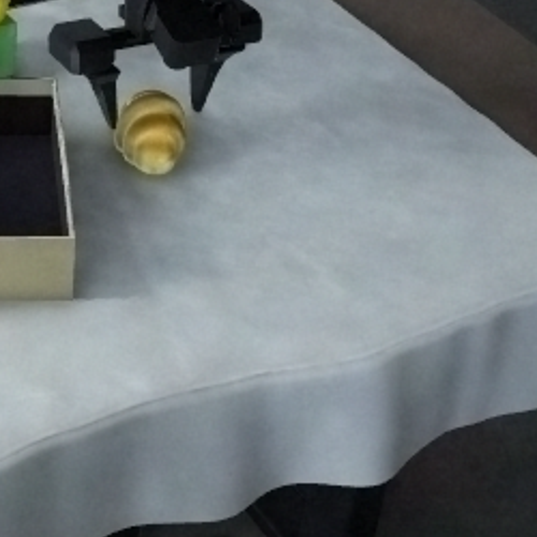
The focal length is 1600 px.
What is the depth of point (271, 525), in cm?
209.5
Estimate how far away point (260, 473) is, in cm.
128.6
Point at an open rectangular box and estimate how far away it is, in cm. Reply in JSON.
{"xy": [3, 196], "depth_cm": 140.5}
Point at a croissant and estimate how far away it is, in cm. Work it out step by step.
Location: (160, 114)
Edges: (150, 90), (150, 173)
Apparent size = 173 - 90 = 83 px
Actual size ~ 7.6 cm
Distance from the camera = focal length * actual size / apparent size = 1600 * 7.6 / 83 = 146.5 cm
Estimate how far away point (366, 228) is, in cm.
140.7
